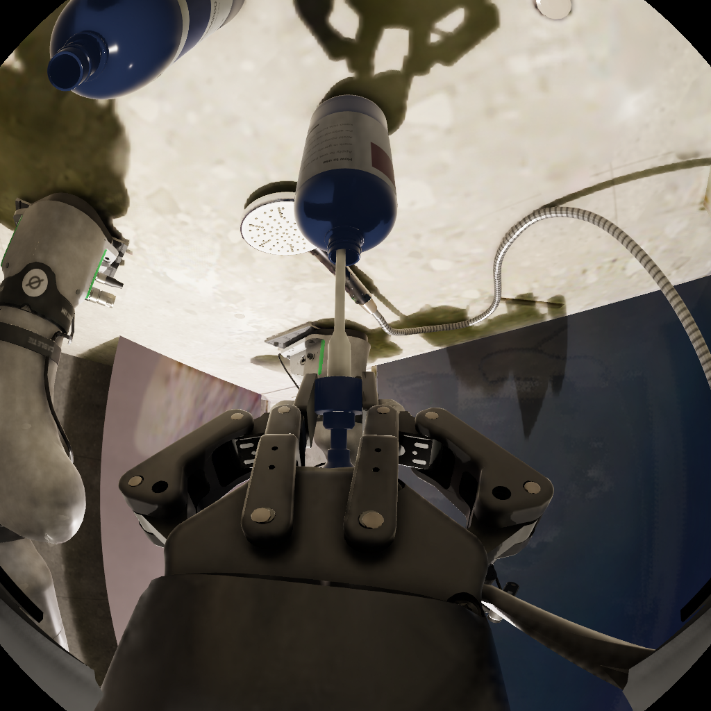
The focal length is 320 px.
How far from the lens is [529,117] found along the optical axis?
207mm

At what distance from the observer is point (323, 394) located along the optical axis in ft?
0.48

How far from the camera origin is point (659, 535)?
336 mm

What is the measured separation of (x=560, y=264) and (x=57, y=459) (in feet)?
2.38

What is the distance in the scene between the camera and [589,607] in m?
0.38

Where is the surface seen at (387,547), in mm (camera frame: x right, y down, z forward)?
(7, 44, 63)

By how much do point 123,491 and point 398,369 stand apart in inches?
33.64

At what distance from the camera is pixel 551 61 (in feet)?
0.47

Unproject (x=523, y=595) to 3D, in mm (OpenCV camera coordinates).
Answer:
(374, 535, 490)

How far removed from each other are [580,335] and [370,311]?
0.47 m

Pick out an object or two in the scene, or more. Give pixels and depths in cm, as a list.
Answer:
- pump bottle [364, 216]: 17.8 cm
- silver shower hose [528, 221]: 33.7 cm

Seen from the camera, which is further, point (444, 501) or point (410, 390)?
point (410, 390)

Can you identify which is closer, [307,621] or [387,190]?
[307,621]

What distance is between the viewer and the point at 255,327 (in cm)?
69.1

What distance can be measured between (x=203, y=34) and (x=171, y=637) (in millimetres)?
234

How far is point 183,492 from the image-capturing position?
3.18 inches

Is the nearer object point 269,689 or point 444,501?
point 269,689

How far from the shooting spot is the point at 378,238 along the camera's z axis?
198 millimetres
